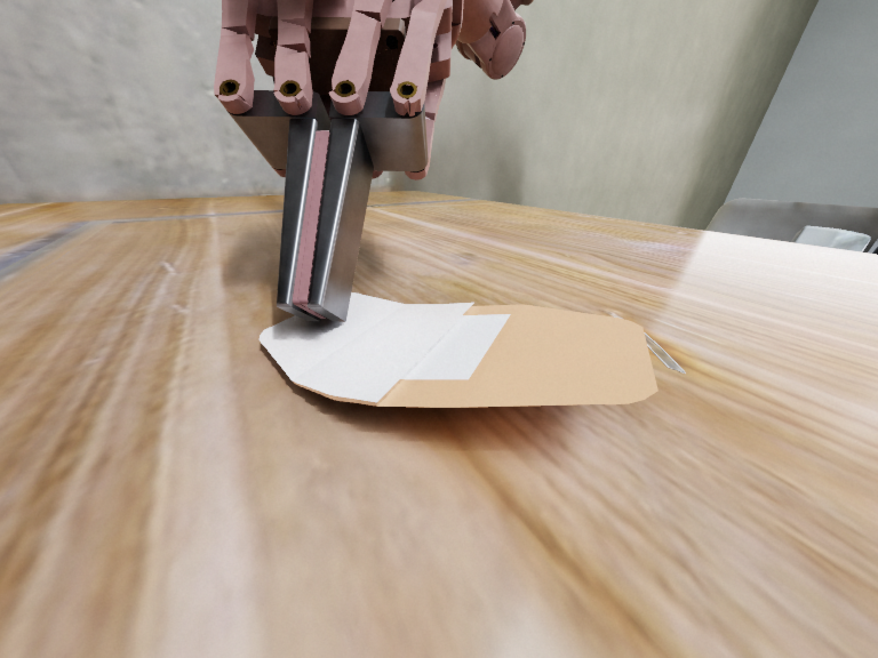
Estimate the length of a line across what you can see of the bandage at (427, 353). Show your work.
Actual span ≈ 9.7 cm
Edge pixels: (260, 342), (652, 369)
Apparent span = sqrt((652 - 260)^2 + (369 - 342)^2) = 393 px
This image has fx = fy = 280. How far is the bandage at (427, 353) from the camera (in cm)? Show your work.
Depth = focal length * actual span / apparent span = 280 * 9.7 / 393 = 6.9 cm
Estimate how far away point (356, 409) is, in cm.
6.5
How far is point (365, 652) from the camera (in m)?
0.032
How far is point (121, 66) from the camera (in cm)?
35.5
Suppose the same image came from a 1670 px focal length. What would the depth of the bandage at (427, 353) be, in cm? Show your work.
Depth = focal length * actual span / apparent span = 1670 * 9.7 / 393 = 41.2 cm
